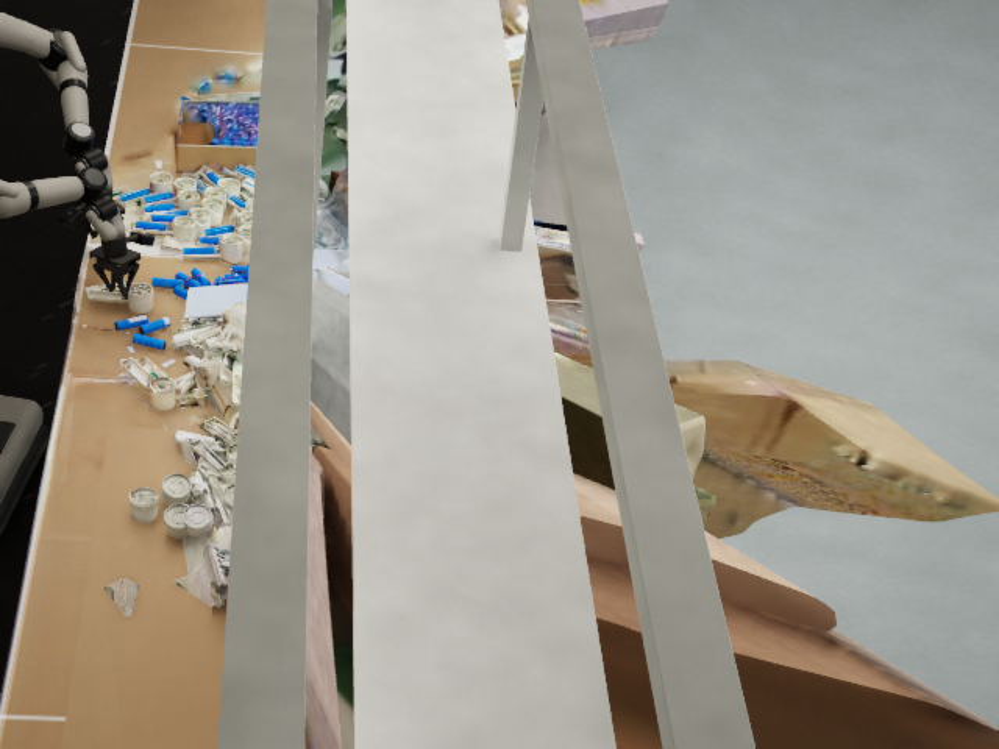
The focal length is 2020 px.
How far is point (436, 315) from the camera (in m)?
3.44
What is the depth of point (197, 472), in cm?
413.9
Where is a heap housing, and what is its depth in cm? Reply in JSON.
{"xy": [205, 379], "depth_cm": 434.6}
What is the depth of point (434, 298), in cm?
348.1
